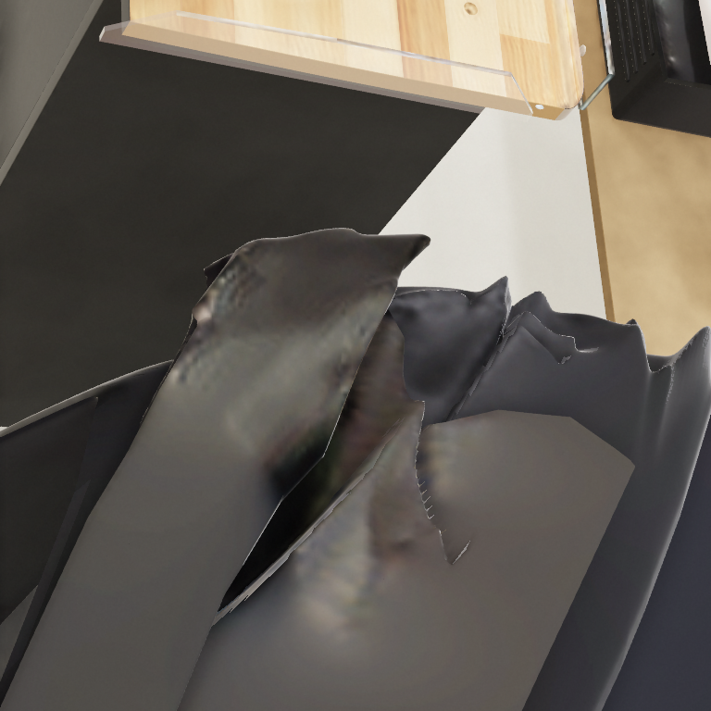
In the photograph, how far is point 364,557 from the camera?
1.037 metres

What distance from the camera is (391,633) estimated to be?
1032mm

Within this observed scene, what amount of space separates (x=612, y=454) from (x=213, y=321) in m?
0.203

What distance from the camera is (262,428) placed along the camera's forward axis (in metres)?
1.037

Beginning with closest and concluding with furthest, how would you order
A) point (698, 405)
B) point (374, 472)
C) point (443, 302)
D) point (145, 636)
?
point (145, 636), point (374, 472), point (443, 302), point (698, 405)

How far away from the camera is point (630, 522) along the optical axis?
1139mm

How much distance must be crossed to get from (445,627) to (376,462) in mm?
81

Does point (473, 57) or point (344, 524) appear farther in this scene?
point (473, 57)

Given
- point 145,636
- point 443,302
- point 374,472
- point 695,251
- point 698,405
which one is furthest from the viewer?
point 695,251

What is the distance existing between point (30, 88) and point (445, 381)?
1.091 ft

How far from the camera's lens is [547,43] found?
1232 millimetres

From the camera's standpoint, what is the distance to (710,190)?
174.9 cm

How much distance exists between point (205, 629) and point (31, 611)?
77 millimetres

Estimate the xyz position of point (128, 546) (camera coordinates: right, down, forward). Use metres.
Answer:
(-0.097, 0.082, 0.996)

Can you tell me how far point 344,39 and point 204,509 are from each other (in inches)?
11.27

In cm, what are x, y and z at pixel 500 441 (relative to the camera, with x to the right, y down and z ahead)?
(6.8, 4.0, 108.6)

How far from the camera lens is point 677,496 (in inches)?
46.10

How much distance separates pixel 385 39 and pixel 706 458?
27.4 cm

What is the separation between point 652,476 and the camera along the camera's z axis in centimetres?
115.7

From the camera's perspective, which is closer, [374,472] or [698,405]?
[374,472]

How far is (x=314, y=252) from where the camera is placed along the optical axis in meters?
1.084

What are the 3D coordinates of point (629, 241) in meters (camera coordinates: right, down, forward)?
(0.200, -0.083, 1.693)
